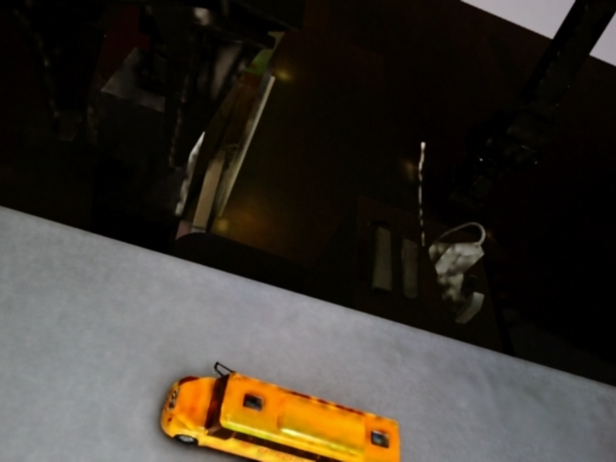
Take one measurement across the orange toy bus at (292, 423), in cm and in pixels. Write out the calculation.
True span ≈ 19.3 cm
Endpoints: (168, 395), (399, 447)
Span in pixels = sqrt((399 - 168)^2 + (447 - 395)^2) = 237 px
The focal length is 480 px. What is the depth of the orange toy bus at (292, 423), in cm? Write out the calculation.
Distance = focal length * true span / span in pixels = 480 * 19.3 / 237 = 39.1 cm
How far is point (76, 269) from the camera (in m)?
0.466
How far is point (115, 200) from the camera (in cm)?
80.9
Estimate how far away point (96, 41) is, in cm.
29.7
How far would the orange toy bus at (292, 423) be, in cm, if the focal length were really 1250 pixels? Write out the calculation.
Distance = focal length * true span / span in pixels = 1250 * 19.3 / 237 = 101.8 cm
